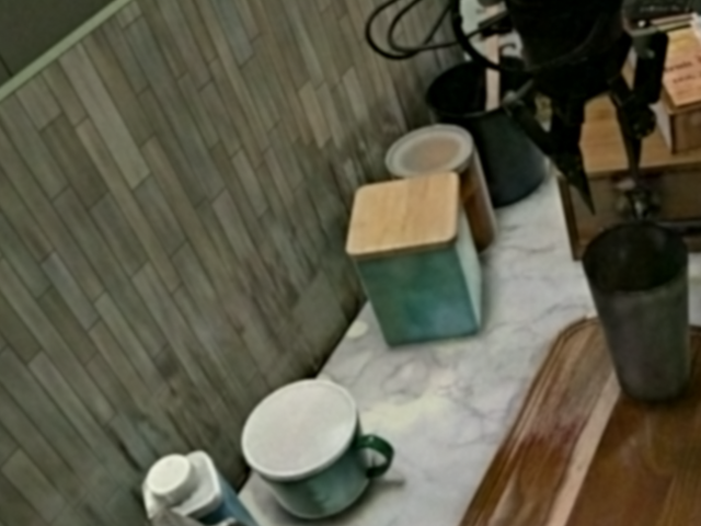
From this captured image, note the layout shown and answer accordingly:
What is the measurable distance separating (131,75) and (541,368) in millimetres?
480

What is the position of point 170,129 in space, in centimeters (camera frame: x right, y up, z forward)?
(-15.6, 11.6, 79.3)

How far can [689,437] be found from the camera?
789mm

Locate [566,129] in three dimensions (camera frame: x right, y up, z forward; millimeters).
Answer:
(168, 103, 683)

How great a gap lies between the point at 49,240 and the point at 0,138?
8.7 centimetres

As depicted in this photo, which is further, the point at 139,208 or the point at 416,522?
the point at 416,522

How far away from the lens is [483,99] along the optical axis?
1.196 m

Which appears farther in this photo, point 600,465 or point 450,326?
point 450,326

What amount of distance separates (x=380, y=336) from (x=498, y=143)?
27.8 centimetres

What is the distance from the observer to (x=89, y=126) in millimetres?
722

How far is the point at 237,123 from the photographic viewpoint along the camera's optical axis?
0.863 metres

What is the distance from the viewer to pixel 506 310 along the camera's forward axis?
1.003 m

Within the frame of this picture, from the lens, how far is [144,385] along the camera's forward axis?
807 millimetres

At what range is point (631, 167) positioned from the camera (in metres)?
0.741

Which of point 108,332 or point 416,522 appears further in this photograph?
point 416,522

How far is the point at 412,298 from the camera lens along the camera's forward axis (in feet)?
3.155

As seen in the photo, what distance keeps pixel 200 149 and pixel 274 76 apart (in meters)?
0.125
